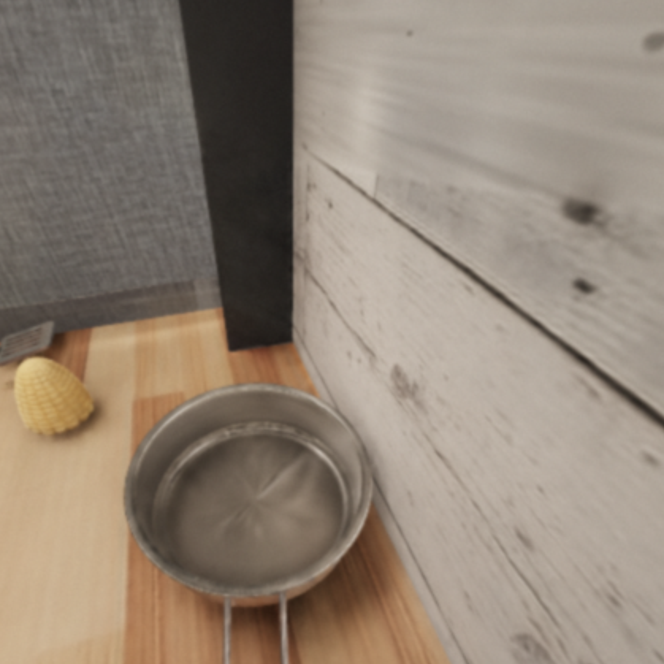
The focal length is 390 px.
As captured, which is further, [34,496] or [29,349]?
[29,349]

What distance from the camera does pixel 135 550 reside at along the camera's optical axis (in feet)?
0.459

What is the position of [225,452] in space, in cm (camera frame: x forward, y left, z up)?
(18.5, 5.7, -6.5)

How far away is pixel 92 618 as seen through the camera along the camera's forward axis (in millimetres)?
117

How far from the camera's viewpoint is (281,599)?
111 mm

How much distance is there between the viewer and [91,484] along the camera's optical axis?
0.537ft

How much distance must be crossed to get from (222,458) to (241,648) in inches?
3.33

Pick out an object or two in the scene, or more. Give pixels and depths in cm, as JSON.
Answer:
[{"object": "silver metal pan", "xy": [249, 503], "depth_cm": 16.2}, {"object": "yellow corn", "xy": [45, 379], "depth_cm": 17.6}]

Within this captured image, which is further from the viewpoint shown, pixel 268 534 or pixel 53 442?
pixel 53 442

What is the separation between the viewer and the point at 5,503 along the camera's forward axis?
15.0 cm

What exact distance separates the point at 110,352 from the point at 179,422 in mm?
115

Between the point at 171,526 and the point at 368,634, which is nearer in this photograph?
the point at 368,634

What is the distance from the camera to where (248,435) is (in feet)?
0.643

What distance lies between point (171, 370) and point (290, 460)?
0.107 meters

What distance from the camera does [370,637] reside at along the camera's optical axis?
0.125 metres

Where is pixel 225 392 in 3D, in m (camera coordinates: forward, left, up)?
(0.184, 0.055, -0.033)

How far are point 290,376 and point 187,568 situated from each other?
12.8cm

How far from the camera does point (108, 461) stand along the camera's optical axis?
0.175 metres
